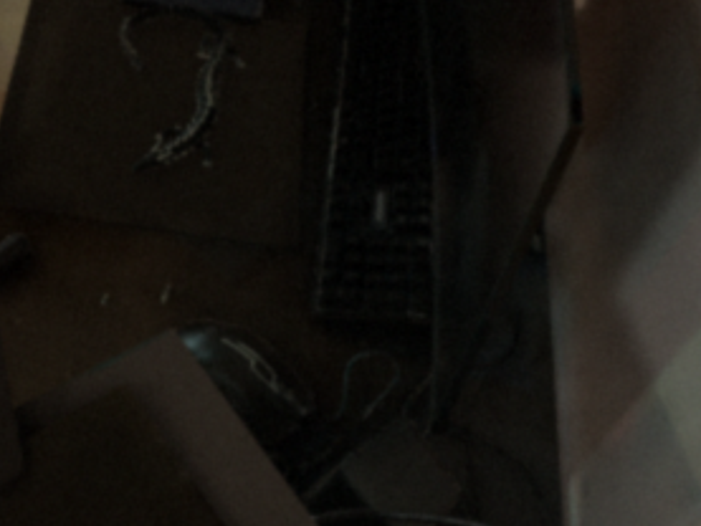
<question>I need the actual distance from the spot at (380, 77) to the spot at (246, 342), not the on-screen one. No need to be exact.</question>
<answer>approx. 36 cm</answer>
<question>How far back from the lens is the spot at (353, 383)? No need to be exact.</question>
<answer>approx. 94 cm</answer>
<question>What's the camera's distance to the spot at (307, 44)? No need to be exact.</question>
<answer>approx. 116 cm</answer>
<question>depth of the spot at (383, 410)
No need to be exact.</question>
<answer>approx. 93 cm</answer>
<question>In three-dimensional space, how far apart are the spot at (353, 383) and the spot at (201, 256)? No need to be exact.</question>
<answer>approx. 17 cm</answer>
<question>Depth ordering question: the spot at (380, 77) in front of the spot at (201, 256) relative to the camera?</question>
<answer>nope</answer>
